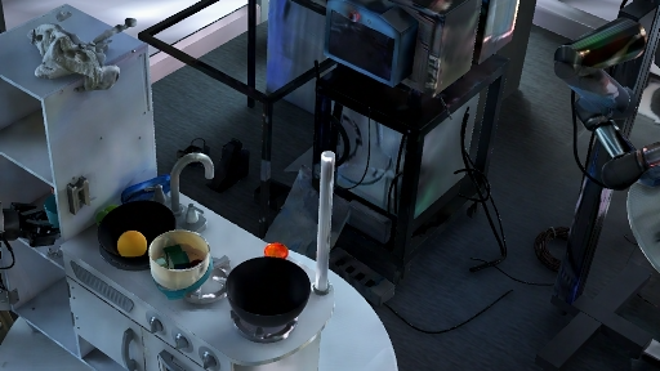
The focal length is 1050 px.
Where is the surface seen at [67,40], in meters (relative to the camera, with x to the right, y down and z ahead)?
(-0.523, -0.289, 2.100)

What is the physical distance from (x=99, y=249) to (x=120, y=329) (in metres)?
0.18

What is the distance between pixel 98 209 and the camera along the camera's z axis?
233.2cm

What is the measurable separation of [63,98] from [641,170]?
1573 mm

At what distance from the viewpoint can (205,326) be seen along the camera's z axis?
2.12 metres

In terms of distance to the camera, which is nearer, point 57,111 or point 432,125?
point 57,111

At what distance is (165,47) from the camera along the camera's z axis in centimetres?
390.0

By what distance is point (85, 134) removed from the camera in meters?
2.19

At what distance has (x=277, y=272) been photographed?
2.16 m

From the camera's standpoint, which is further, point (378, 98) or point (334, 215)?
point (334, 215)

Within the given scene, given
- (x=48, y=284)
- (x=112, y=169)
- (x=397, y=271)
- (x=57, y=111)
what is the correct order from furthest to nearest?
(x=397, y=271) > (x=48, y=284) > (x=112, y=169) > (x=57, y=111)

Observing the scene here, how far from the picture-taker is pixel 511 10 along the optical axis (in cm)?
364.6

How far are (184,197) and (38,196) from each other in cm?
37.9

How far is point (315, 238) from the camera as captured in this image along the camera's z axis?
3.95m

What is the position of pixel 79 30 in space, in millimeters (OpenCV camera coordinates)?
(-537, -333, 2255)

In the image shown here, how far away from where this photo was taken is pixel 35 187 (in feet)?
8.21

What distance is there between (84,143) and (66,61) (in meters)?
0.19
